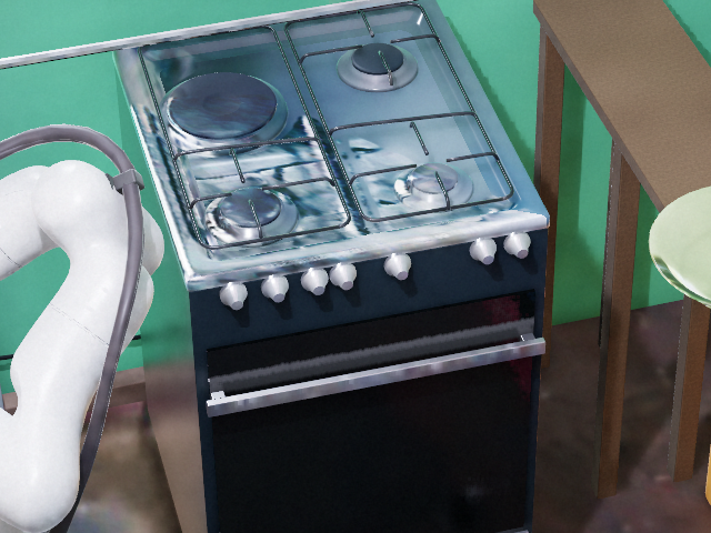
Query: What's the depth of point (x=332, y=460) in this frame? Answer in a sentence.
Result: The estimated depth of point (x=332, y=460) from the camera is 3.4 m.
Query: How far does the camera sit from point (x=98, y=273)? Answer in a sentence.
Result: Looking through the camera, point (x=98, y=273) is about 2.9 m away.
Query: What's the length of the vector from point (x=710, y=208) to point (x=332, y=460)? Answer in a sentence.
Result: As the crow flies, point (x=710, y=208) to point (x=332, y=460) is 0.7 m.
